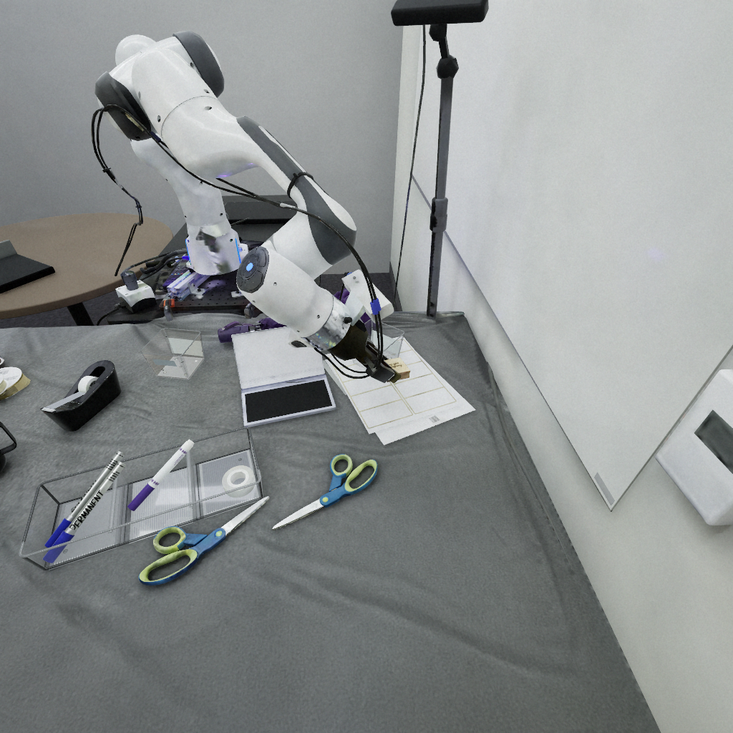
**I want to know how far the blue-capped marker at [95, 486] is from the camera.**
634 millimeters

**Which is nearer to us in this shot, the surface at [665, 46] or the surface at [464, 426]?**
the surface at [665, 46]

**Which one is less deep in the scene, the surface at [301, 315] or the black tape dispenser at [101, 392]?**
the surface at [301, 315]

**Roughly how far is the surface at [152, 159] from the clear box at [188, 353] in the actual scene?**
505 millimeters

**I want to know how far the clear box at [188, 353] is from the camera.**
883 millimeters

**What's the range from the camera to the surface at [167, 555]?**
588 millimeters

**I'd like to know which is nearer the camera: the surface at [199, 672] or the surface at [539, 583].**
the surface at [199, 672]

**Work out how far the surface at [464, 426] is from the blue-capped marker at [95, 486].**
662 millimeters

